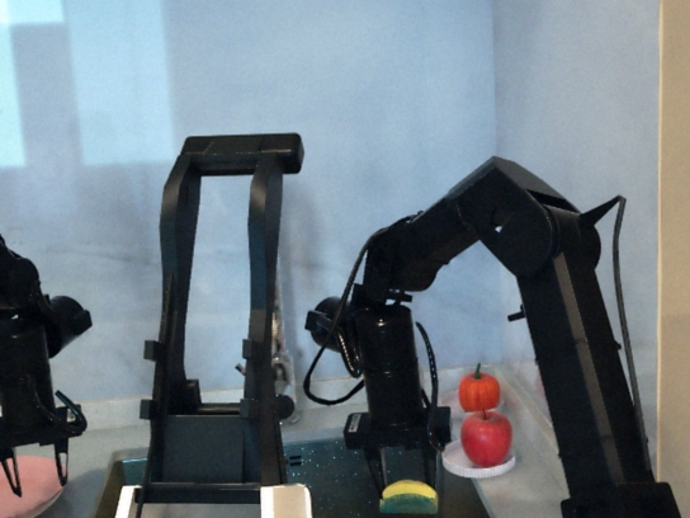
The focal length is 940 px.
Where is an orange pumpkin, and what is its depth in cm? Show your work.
Location: (480, 385)
Edges: (462, 377), (494, 408)
Size in pixels = √((494 - 462)² + (408 - 377)²) = 45 px
Actual size ≈ 6.8 cm
Distance = focal length · actual size / size in pixels = 940 · 6.8 / 45 = 142.0 cm
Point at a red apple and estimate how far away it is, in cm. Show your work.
Location: (490, 437)
Edges: (486, 410), (486, 467)
Size in pixels = 467 - 410 = 57 px
Actual size ≈ 7.6 cm
Distance = focal length · actual size / size in pixels = 940 · 7.6 / 57 = 125.3 cm
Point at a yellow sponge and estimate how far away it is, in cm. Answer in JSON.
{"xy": [414, 491], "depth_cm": 95.3}
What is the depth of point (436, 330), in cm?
152.8
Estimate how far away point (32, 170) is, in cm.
138.6
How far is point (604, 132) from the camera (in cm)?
101.7
